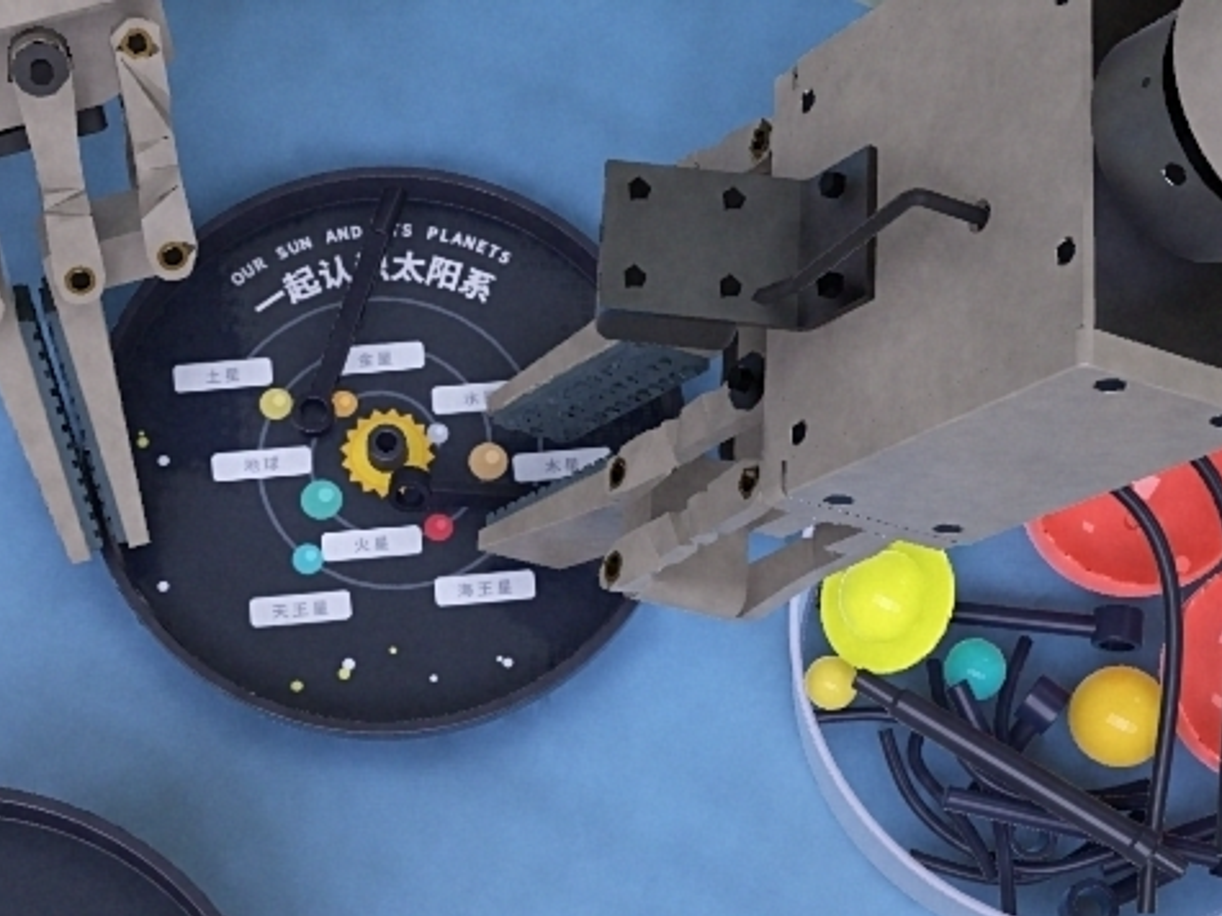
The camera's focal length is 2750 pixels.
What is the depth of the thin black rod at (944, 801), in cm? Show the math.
True span ≈ 3.5 cm
Endpoints: (908, 739), (992, 883)
Span in pixels = √((992 − 908)² + (883 − 739)²) = 167 px
Distance from the camera = focal length × true span / span in pixels = 2750 × 3.5 / 167 = 57.6 cm
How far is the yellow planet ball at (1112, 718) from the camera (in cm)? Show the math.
True span ≈ 2.0 cm
Endpoints: (1108, 763), (1119, 666)
Span in pixels = √((1119 − 1108)² + (763 − 666)²) = 98 px
Distance from the camera = focal length × true span / span in pixels = 2750 × 2.0 / 98 = 56.1 cm
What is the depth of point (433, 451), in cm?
58.9
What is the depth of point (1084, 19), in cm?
41.2
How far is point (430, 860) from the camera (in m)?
0.566
